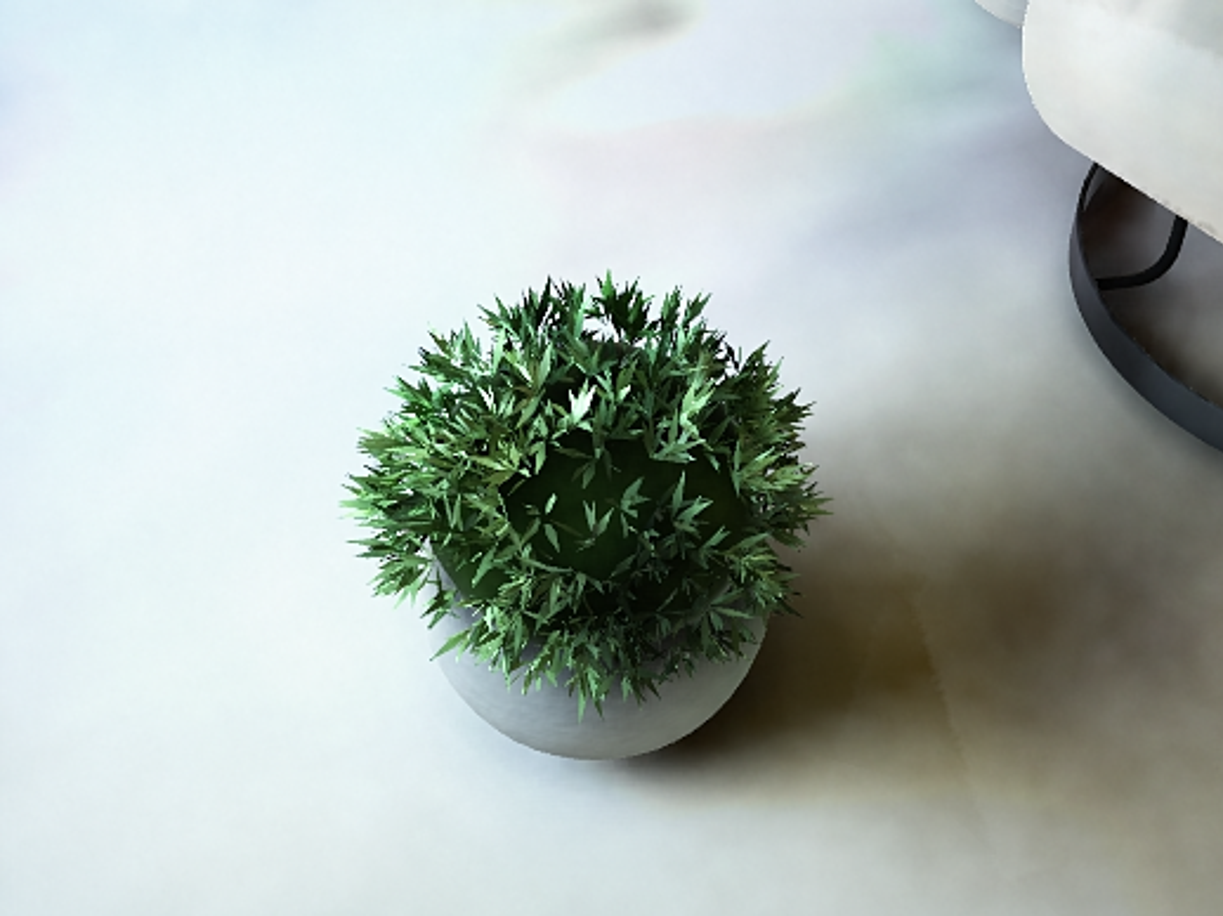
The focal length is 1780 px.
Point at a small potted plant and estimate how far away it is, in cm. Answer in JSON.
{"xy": [600, 598], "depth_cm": 39.5}
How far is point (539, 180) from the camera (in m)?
0.611
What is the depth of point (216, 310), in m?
0.561
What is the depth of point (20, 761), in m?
0.451
